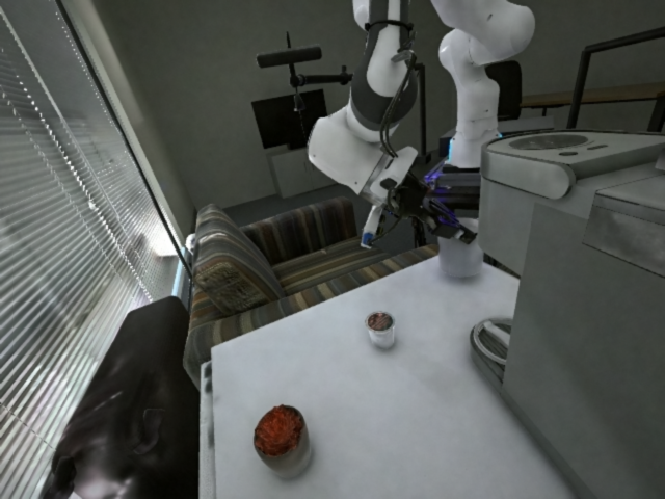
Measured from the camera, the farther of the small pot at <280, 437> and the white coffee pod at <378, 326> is the white coffee pod.
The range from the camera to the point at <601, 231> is nineteen centimetres.
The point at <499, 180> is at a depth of twenty-six centimetres.
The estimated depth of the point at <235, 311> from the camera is seventy-two centimetres.
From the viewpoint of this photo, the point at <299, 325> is fifty-five centimetres away.
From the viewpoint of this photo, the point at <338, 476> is thirty-two centimetres away.
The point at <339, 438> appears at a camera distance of thirty-five centimetres.
